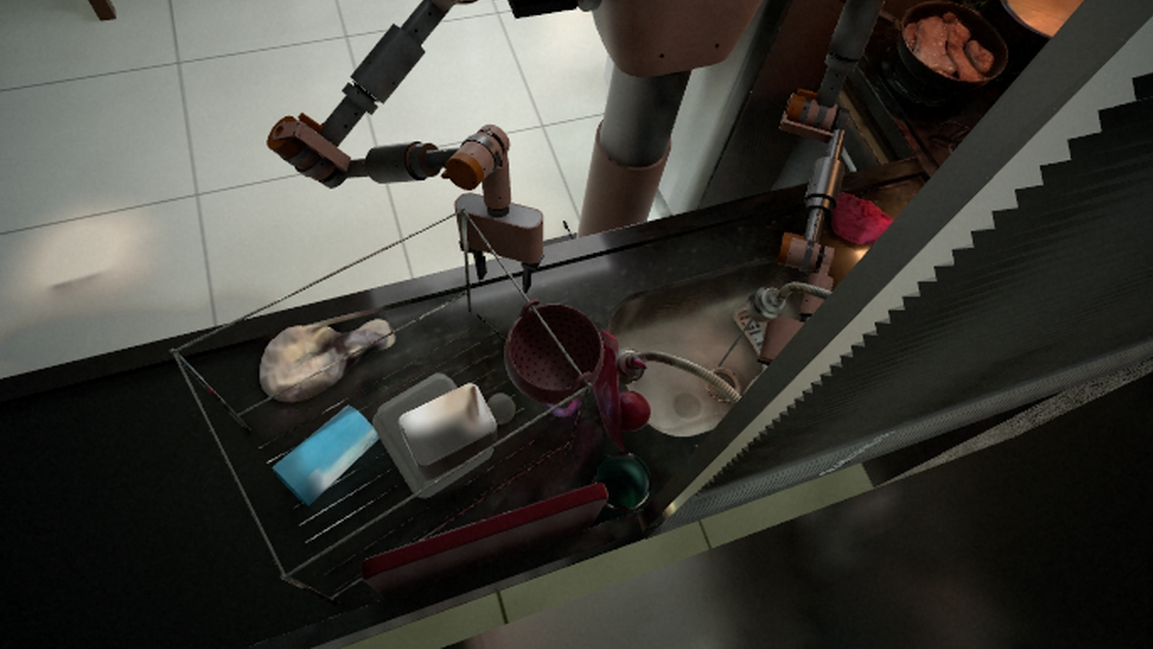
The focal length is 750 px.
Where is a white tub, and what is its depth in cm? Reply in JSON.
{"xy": [461, 422], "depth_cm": 112.6}
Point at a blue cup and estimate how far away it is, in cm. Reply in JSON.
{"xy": [343, 429], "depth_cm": 116.6}
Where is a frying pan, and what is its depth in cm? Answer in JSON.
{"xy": [919, 71], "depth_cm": 165.0}
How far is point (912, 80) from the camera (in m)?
1.74
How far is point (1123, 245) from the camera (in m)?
0.47
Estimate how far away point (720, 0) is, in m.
1.26
